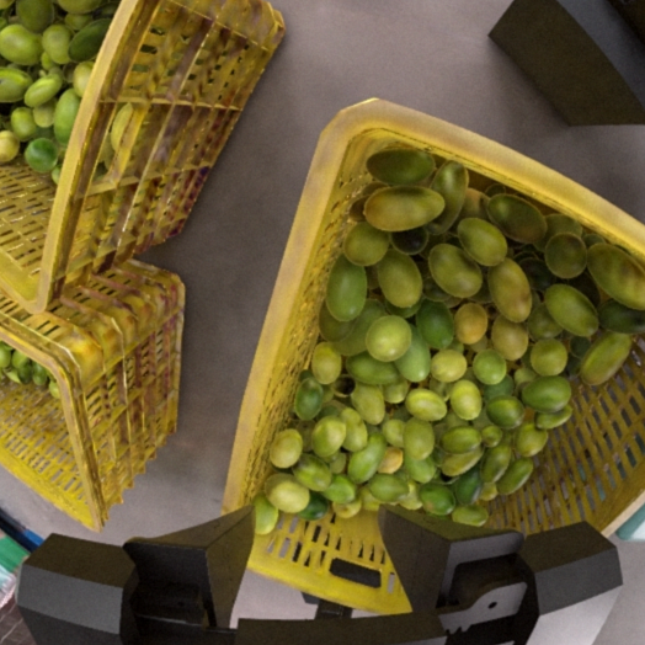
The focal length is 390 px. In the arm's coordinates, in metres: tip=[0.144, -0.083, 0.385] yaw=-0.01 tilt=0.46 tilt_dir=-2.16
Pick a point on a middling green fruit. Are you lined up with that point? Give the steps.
Middling green fruit: pixel (504, 409)
Spot straight below the gripper: (381, 269)
Error right in the picture ~ 0.164 m
Error up in the picture ~ -0.103 m
Picture right, in the arm's axes = (cos(yaw), sin(yaw)) = (cos(-0.01), sin(-0.01)) = (1.000, -0.010)
Picture up, in the arm's axes = (-sin(yaw), cos(yaw)) = (0.010, 1.000)
Move = error right * picture right + error up * picture up = 0.164 * (1.000, -0.010) + (-0.103) * (0.010, 1.000) = (0.163, -0.105) m
Target = tip + move = (0.144, -0.083) + (0.163, -0.105) = (0.307, -0.188) m
Length of the move = sqrt(0.163**2 + (-0.105)**2) = 0.194 m
Lined up (within 0.02 m)? 0.194 >= 0.02, so no
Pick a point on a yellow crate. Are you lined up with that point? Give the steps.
Yellow crate: pixel (159, 310)
Spot straight below the gripper: (381, 269)
Error right in the picture ~ -0.290 m
Error up in the picture ~ -0.064 m
Picture right, in the arm's axes = (cos(yaw), sin(yaw)) = (cos(-0.01), sin(-0.01)) = (1.000, -0.010)
Picture up, in the arm's axes = (-sin(yaw), cos(yaw)) = (0.010, 1.000)
Move = error right * picture right + error up * picture up = -0.290 * (1.000, -0.010) + (-0.064) * (0.010, 1.000) = (-0.291, -0.061) m
Target = tip + move = (0.144, -0.083) + (-0.291, -0.061) = (-0.147, -0.144) m
Length of the move = sqrt((-0.291)**2 + (-0.061)**2) = 0.297 m
Lined up (within 0.02 m)? 0.297 >= 0.02, so no
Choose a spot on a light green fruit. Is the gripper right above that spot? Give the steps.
Light green fruit: pixel (394, 340)
Spot straight below the gripper: (381, 269)
Error right in the picture ~ 0.025 m
Error up in the picture ~ -0.021 m
Picture right, in the arm's axes = (cos(yaw), sin(yaw)) = (cos(-0.01), sin(-0.01)) = (1.000, -0.010)
Picture up, in the arm's axes = (-sin(yaw), cos(yaw)) = (0.010, 1.000)
Move = error right * picture right + error up * picture up = 0.025 * (1.000, -0.010) + (-0.021) * (0.010, 1.000) = (0.025, -0.021) m
Target = tip + move = (0.144, -0.083) + (0.025, -0.021) = (0.169, -0.104) m
Length of the move = sqrt(0.025**2 + (-0.021)**2) = 0.033 m
Lined up (within 0.02 m)? 0.033 >= 0.02, so no
